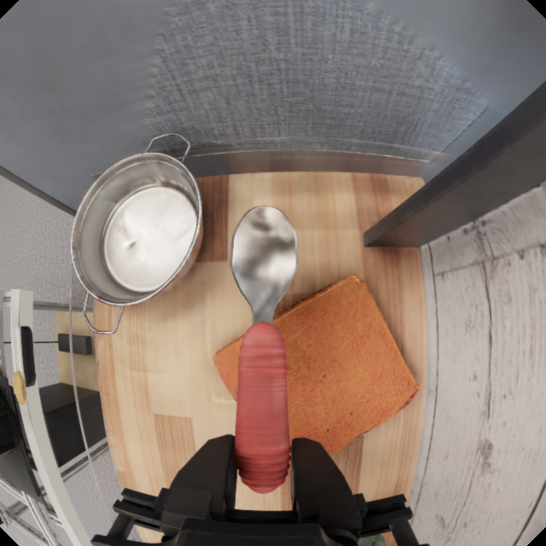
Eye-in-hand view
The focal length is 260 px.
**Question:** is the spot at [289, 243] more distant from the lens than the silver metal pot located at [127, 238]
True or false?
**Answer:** false

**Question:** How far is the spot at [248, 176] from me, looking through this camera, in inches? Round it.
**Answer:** 7

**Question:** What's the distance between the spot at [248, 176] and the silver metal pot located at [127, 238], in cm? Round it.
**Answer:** 10

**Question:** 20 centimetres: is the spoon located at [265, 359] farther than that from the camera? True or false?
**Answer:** false

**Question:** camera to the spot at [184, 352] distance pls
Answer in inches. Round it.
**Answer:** 6

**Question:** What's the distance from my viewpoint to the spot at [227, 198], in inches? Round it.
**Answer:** 7

